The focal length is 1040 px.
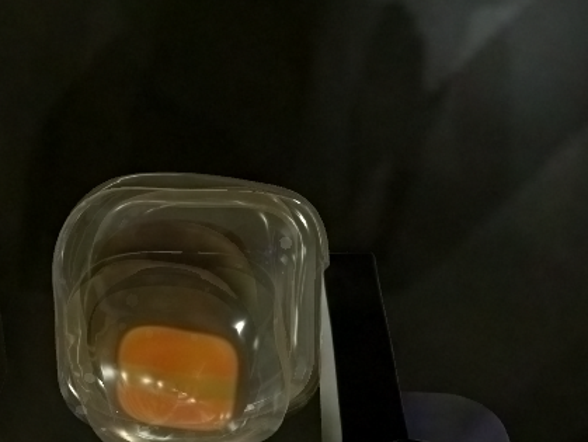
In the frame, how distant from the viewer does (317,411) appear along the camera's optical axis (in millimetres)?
168

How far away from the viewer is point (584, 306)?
16.4cm

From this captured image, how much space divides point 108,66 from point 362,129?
1.50 inches

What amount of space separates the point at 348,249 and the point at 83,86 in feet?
0.153

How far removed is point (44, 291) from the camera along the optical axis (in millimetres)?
159

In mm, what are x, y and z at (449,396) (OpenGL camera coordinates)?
(18, -20, -124)

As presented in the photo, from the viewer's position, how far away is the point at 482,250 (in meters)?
0.160

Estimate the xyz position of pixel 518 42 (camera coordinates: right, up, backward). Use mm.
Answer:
(32, 26, -149)

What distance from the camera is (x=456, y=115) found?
15.2 centimetres

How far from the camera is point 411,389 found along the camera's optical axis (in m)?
0.167

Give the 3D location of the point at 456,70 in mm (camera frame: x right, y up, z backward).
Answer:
(23, 22, -150)

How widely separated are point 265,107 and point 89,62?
0.086 ft

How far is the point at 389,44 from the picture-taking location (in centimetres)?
14.8

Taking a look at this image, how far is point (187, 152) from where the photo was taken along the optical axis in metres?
0.152

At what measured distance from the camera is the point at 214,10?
0.476 ft
